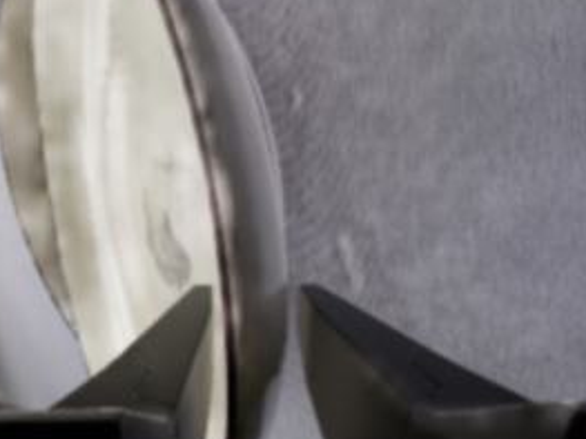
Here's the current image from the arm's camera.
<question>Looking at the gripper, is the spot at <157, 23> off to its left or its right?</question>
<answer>Left.</answer>
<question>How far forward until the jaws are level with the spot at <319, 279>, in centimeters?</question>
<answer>4.5 cm.</answer>
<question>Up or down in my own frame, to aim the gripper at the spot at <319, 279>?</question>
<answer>Down.</answer>
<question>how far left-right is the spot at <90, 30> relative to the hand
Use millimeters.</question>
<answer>50 mm to the left.</answer>
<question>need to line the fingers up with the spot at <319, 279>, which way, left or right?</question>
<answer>Right.</answer>
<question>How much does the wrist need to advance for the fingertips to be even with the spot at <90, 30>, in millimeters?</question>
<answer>97 mm.</answer>
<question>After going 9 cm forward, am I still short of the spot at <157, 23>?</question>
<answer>Nope.</answer>
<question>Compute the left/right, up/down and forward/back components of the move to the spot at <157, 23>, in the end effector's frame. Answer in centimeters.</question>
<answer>2.3 cm to the left, 5.8 cm up, 4.9 cm forward.</answer>
